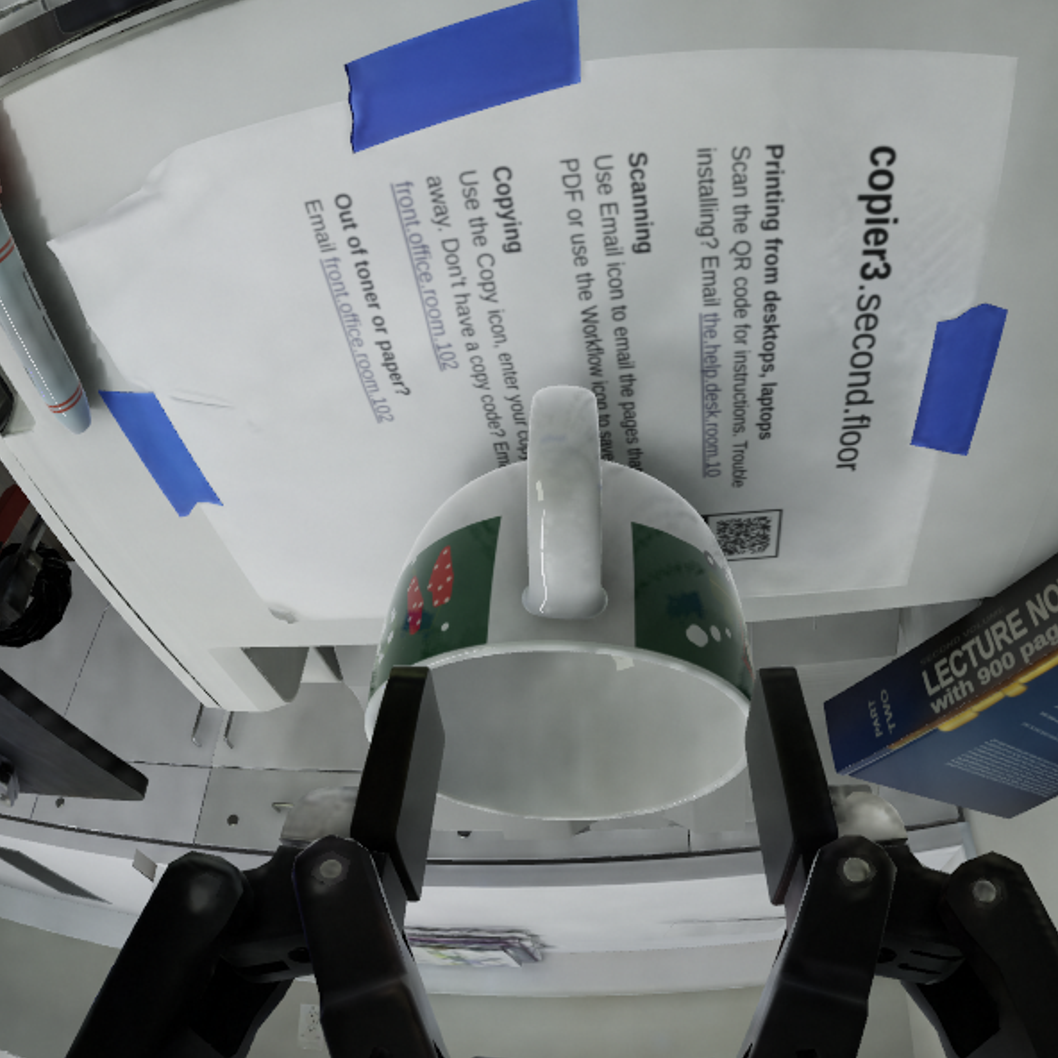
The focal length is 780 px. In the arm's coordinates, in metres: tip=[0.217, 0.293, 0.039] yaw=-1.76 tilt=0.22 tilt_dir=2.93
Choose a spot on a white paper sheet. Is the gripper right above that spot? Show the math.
White paper sheet: pixel (390, 322)
Going straight down, the gripper lands at: (595, 484)
Error right in the picture: about -0.062 m
Error up in the picture: about 0.002 m
Picture right, in the arm's axes = (cos(yaw), sin(yaw)) = (cos(-1.76), sin(-1.76)) = (-0.188, -0.982)
Picture up, in the arm's axes = (-sin(yaw), cos(yaw)) = (0.982, -0.188)
Move = error right * picture right + error up * picture up = -0.062 * (-0.188, -0.982) + 0.002 * (0.982, -0.188) = (0.014, 0.061) m
Goal = tip + move = (0.217, 0.293) + (0.014, 0.061) = (0.231, 0.354) m
Length of the move = sqrt(0.014^2 + 0.061^2) = 0.063 m
Lined up (within 0.02 m)? 0.063 >= 0.02, so no
